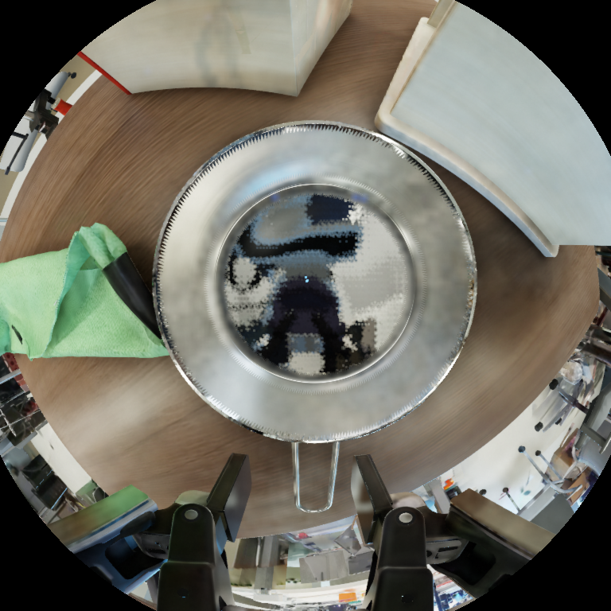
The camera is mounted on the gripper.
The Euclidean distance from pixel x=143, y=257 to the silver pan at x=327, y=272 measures 9.7 centimetres.
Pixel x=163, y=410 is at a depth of 12.0 centimetres.
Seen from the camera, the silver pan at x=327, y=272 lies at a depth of 10.3 centimetres.
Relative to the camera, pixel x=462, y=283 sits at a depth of 8.5 centimetres.
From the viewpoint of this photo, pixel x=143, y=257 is 10.3 centimetres away.
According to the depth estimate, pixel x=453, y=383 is 11.5 centimetres from the camera.
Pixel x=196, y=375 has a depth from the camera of 9.2 centimetres.
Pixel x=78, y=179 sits 9.3 centimetres from the camera.
